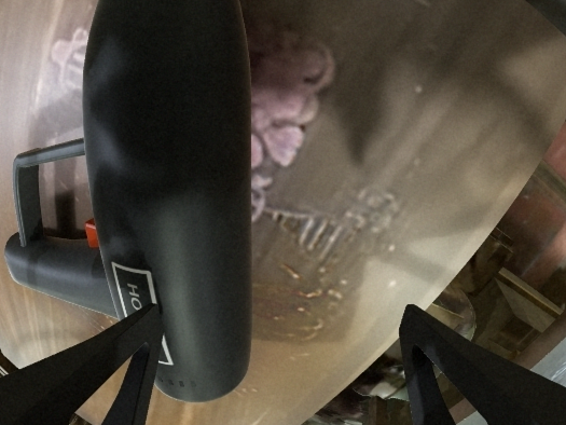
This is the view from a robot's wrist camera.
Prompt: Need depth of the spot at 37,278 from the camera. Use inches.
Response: 7.1 inches

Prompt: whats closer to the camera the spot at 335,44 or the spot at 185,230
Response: the spot at 185,230

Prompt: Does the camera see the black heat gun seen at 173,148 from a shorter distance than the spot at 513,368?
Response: no

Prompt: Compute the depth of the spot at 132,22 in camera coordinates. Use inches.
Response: 3.2 inches

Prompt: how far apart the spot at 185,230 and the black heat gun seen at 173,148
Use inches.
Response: 1.1 inches

